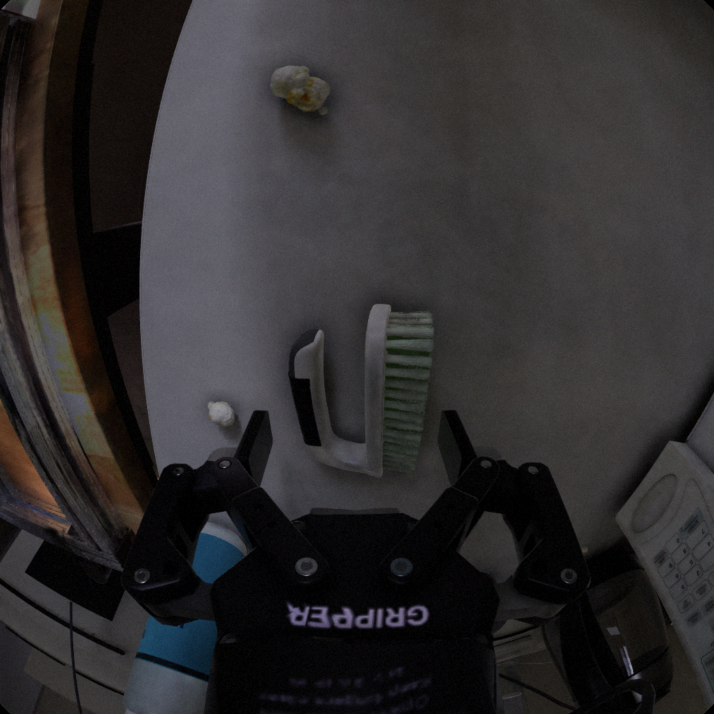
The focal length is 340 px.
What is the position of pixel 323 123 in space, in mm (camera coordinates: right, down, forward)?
(-15, -107, 131)

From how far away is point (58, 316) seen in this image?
0.547 feet

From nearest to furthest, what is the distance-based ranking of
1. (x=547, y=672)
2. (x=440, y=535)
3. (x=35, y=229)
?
(x=440, y=535), (x=35, y=229), (x=547, y=672)

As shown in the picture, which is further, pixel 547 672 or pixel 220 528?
pixel 547 672

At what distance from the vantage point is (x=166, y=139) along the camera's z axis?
130 mm

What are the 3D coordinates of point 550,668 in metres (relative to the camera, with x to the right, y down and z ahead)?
(0.501, 0.807, 0.523)

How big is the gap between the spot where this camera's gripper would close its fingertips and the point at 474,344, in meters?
0.07

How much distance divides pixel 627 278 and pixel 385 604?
21.2 centimetres

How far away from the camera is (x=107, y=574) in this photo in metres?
0.27

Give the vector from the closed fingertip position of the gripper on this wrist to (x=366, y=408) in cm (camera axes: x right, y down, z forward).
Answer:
(0.5, -0.5, -2.6)

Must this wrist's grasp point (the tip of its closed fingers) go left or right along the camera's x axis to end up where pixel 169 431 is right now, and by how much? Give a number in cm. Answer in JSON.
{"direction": "left", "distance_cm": 12.7}

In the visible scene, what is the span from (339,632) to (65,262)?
0.817 ft

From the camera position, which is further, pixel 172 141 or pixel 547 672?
pixel 547 672

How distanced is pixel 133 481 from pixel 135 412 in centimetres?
110.0

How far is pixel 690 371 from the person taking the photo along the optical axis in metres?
0.19

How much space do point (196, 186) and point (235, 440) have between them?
15.4 cm

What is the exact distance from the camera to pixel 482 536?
261mm

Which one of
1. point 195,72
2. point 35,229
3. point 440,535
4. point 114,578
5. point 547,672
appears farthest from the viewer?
point 114,578

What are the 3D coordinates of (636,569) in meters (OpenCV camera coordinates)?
(0.342, 0.260, 0.263)

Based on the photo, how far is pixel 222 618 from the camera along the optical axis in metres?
0.07

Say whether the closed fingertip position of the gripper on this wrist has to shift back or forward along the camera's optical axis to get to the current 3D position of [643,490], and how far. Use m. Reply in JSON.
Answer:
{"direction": "forward", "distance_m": 0.037}

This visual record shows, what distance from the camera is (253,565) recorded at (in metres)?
0.09

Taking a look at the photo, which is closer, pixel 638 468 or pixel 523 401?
pixel 523 401

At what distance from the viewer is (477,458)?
0.12m

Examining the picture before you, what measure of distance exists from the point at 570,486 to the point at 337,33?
34.6 centimetres

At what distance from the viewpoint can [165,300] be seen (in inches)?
6.61

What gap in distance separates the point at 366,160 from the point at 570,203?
0.356 feet
